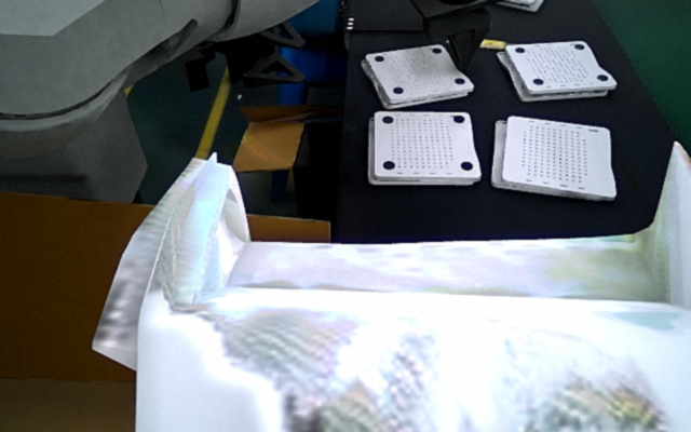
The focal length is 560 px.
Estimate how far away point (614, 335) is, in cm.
25.6
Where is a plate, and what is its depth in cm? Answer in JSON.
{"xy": [370, 159], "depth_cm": 55.6}
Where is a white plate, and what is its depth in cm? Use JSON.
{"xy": [409, 83], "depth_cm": 63.9}
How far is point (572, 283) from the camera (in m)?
0.360
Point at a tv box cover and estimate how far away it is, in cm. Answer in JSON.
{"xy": [500, 139], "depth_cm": 57.4}
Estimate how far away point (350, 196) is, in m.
0.525
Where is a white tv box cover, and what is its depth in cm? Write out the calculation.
Location: (576, 156)
Edges: (504, 150), (611, 164)
Apparent size = sqrt((611 - 504)^2 + (164 - 150)^2) = 108 px
Physical size: about 10.2 cm
Distance from the camera = focal length * physical size / apparent size = 560 * 10.2 / 108 = 52.9 cm
